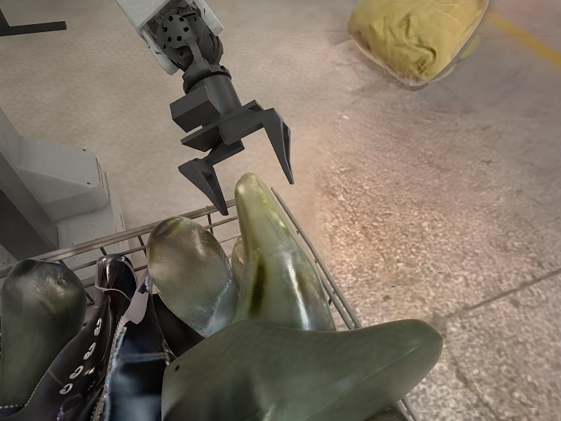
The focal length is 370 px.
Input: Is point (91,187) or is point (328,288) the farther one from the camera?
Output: point (91,187)
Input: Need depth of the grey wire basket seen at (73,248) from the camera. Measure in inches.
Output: 18
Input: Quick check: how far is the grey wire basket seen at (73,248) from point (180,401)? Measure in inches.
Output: 10
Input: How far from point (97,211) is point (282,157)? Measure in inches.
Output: 45
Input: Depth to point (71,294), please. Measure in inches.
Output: 17
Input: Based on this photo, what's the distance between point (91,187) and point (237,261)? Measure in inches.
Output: 39
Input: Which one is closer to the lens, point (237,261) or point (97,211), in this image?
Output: point (237,261)
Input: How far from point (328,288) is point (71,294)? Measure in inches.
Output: 12
